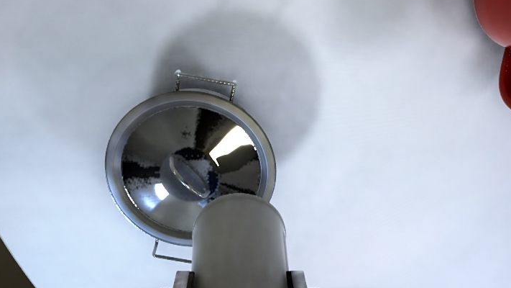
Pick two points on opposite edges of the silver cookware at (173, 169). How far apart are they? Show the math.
True span ≈ 9.9 cm
Edge pixels: (116, 202), (257, 123)
Span in pixels = √((257 - 116)² + (202 - 123)²) = 162 px
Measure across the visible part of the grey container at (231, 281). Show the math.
True span ≈ 3.4 cm
Edge pixels: (194, 281), (286, 281)
Span in pixels = 286 - 194 = 92 px
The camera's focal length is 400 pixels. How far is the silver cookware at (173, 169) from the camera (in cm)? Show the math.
Depth = focal length × true span / span in pixels = 400 × 9.9 / 162 = 24.4 cm
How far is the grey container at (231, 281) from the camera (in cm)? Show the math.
Depth = focal length × true span / span in pixels = 400 × 3.4 / 92 = 14.8 cm
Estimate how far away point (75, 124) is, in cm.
26.2
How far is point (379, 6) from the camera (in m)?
0.234
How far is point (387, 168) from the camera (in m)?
0.277
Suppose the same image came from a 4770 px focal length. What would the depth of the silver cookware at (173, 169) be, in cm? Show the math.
Depth = focal length × true span / span in pixels = 4770 × 9.9 / 162 = 291.5 cm
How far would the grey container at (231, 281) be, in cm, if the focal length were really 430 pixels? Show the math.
Depth = focal length × true span / span in pixels = 430 × 3.4 / 92 = 15.9 cm
